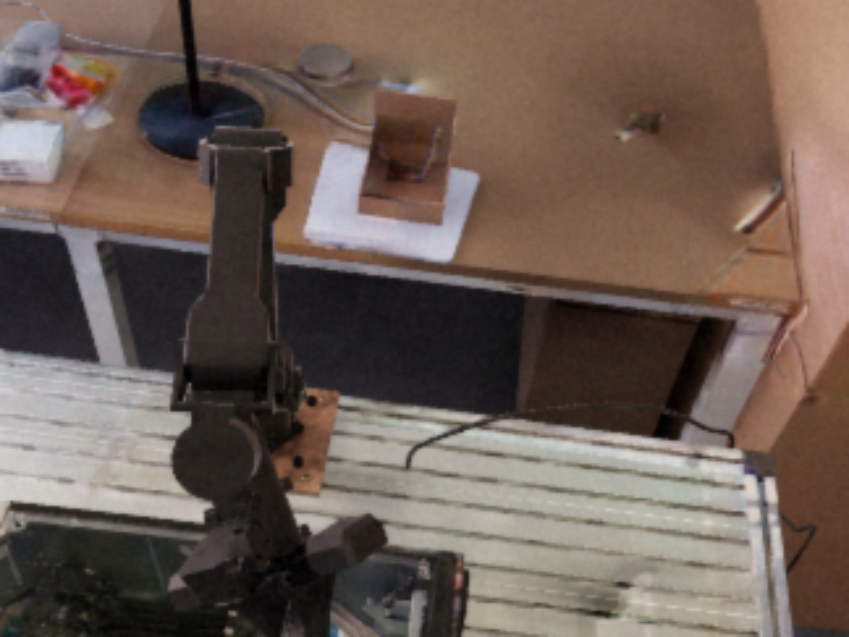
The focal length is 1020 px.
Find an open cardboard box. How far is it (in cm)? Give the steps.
Pixel: (412, 124)
Endpoints: (399, 219), (416, 94)
Apparent span = √((416 - 399)² + (219 - 94)²) = 126 px
Actual span ≈ 19.3 cm
Depth = focal length × actual span / apparent span = 1020 × 19.3 / 126 = 156.2 cm
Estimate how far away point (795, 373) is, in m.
1.590
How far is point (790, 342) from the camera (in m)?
1.633
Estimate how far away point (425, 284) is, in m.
2.587
